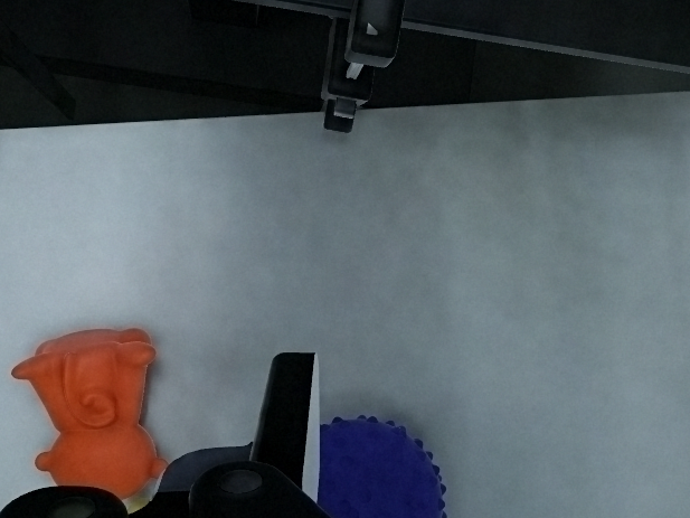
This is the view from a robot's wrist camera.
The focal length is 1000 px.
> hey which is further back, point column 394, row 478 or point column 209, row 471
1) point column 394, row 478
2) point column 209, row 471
1
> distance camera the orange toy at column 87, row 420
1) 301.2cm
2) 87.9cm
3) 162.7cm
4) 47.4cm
4
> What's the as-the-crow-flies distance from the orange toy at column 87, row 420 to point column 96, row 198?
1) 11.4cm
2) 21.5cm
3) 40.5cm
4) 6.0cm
1
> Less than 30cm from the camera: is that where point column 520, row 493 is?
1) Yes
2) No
2
